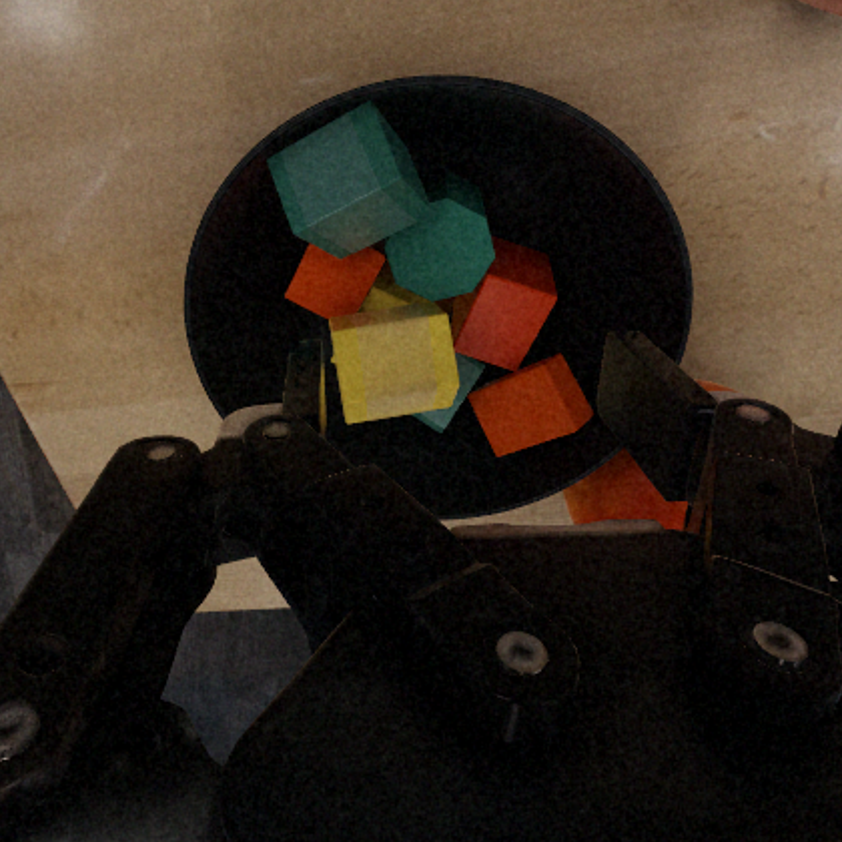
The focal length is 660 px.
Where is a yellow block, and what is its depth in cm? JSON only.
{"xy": [375, 385], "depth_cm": 22.3}
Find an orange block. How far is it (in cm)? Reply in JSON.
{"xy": [508, 415], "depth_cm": 25.8}
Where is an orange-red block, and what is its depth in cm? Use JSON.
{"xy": [522, 301], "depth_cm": 23.9}
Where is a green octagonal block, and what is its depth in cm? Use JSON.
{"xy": [419, 267], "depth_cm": 23.8}
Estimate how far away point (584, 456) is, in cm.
25.3
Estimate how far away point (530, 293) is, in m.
0.24
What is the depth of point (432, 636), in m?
0.07
